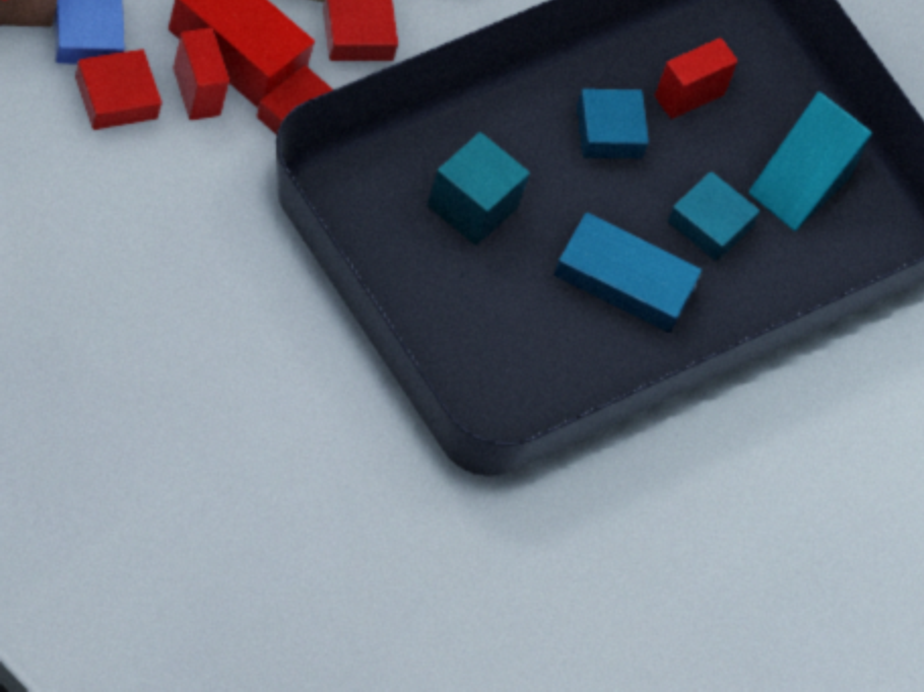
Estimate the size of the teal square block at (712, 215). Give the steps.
Physical span ≈ 3.2 cm
Opposite edges: (688, 191), (738, 241)
Apparent span = sqrt((738 - 688)^2 + (241 - 191)^2) = 71 px
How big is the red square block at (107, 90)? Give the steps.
Physical span ≈ 3.2 cm
Opposite edges: (81, 95), (154, 83)
Apparent span = sqrt((154 - 81)^2 + (95 - 83)^2) = 74 px
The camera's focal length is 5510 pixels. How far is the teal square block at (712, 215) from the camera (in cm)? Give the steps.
Distance = focal length * physical span / apparent span = 5510 * 3.2 / 71 = 248.3 cm
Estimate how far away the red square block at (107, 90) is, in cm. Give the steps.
Distance = focal length * physical span / apparent span = 5510 * 3.2 / 74 = 238.3 cm
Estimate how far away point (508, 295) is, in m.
2.412
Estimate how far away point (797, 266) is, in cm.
245.4
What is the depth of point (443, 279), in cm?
240.9
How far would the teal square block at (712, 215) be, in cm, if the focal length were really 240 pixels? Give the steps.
Distance = focal length * physical span / apparent span = 240 * 3.2 / 71 = 10.8 cm
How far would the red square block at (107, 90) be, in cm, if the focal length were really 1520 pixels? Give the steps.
Distance = focal length * physical span / apparent span = 1520 * 3.2 / 74 = 65.7 cm
